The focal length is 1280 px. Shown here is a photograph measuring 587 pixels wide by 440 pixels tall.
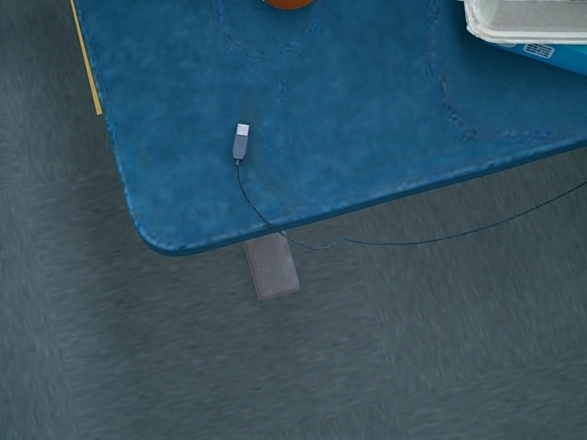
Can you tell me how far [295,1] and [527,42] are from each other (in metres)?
0.253

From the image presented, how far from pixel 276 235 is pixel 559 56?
0.807 m

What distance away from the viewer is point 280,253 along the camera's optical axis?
6.785 feet

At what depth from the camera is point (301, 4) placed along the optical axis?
1.393 m

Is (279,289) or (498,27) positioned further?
(279,289)

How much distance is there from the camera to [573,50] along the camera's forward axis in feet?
4.382

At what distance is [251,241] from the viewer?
2073 mm

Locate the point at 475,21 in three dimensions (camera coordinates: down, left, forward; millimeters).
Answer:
(-205, -187, 1314)

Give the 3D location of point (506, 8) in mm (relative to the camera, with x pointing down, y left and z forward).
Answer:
(-213, -214, 1285)

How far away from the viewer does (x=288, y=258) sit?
206.6cm

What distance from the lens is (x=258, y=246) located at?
2071mm

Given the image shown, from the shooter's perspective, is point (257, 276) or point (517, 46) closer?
point (517, 46)

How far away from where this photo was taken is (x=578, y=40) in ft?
4.310

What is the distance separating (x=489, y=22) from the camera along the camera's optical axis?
4.284 ft

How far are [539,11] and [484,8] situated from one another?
0.054 meters

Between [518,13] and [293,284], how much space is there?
856 mm

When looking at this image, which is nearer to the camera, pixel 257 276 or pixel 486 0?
pixel 486 0
